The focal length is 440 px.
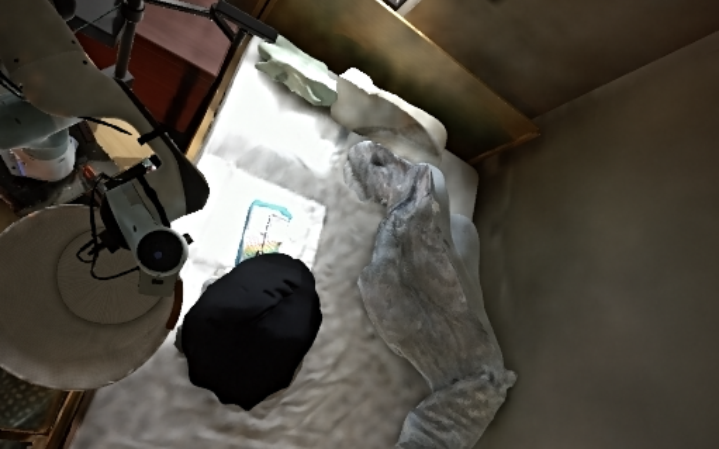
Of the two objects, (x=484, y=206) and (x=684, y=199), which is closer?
(x=684, y=199)

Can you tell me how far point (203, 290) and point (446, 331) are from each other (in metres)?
1.030

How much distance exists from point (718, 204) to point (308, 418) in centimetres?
165.9

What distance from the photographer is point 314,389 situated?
67.58 inches

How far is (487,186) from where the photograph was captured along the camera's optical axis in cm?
256.0

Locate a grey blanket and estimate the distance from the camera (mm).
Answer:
(422, 320), 1897 mm

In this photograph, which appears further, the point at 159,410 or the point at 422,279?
the point at 422,279

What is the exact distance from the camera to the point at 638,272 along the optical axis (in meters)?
1.653

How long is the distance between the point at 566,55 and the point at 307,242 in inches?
57.66

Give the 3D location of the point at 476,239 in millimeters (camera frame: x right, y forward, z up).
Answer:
(599, 2244, -80)

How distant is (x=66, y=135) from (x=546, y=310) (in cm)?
185.8

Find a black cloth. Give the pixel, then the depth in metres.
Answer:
[259,331], 1.539 metres

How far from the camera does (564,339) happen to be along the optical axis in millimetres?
1794

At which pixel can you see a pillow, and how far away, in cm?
(415, 135), 213.9 cm

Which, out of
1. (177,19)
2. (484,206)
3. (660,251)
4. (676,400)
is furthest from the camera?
(484,206)

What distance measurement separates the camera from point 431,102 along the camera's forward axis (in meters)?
2.366

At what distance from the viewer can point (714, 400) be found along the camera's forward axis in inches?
52.01

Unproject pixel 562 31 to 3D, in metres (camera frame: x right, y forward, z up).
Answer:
(0.885, 1.909, 0.842)

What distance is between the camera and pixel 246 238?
1.663 meters

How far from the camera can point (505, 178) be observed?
8.063 ft
